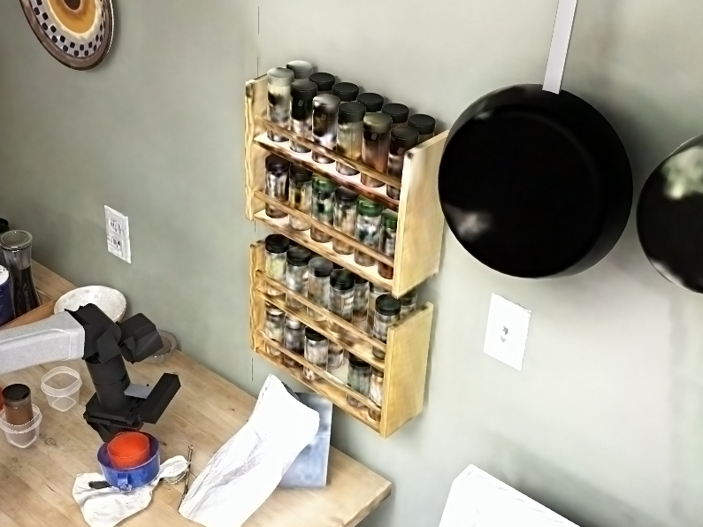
What's the z-distance of the spot at (578,311) from the camera? Looks like 5.1 ft.
Depth to the white crumpled sheet at (228,494), please. Looks like 5.9 ft.
What's the z-distance of the hanging frying pan at (532,187) from the camera? 4.3 ft or so.
